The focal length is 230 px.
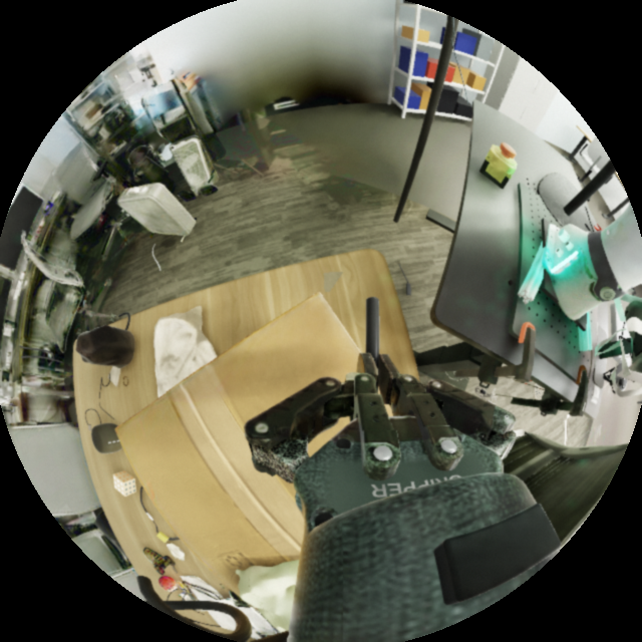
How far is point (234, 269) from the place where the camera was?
1.333 m

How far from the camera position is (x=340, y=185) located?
4.693 ft

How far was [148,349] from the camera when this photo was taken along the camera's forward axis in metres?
0.504

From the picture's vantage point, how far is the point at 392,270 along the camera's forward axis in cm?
125.3

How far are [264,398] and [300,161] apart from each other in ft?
6.248

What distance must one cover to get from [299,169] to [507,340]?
1.780m

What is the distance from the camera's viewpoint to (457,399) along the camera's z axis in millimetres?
100

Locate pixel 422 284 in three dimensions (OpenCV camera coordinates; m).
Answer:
(0.589, -0.212, 1.221)

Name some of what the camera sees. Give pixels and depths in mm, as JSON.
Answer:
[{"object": "stop button", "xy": [493, 169], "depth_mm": 346}, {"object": "pen", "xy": [371, 340], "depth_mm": 168}]

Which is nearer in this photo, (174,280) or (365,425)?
(365,425)

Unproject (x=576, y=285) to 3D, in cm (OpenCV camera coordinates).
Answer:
(44.6, -6.2, 21.4)

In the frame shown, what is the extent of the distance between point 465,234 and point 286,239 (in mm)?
1168

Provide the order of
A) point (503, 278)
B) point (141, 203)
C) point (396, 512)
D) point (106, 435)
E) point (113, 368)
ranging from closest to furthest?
point (396, 512) < point (503, 278) < point (106, 435) < point (113, 368) < point (141, 203)

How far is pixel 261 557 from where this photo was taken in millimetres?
162

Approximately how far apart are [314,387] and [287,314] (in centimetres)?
12.0

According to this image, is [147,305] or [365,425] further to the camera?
[147,305]

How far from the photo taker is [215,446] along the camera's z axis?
0.199 meters

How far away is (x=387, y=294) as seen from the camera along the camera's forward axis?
1.602 ft
